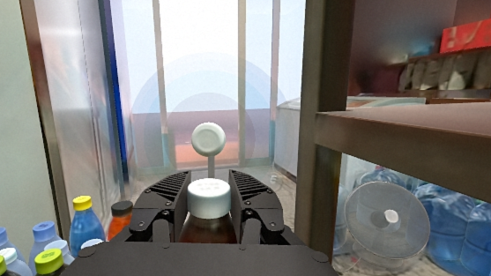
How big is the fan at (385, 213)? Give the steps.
True size ≈ 47.4 cm
Opposite edges: (376, 180), (400, 266)
Apparent size = √((400 − 376)² + (266 − 180)²) = 89 px
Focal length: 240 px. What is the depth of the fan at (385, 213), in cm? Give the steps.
Distance from the camera = focal length × true size ÷ apparent size = 240 × 47.4 ÷ 89 = 127.8 cm
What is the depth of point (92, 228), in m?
0.45
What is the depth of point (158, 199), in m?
0.14
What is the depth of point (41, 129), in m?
0.87
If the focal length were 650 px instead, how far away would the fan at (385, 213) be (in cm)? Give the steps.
Distance from the camera = focal length × true size ÷ apparent size = 650 × 47.4 ÷ 89 = 346.2 cm
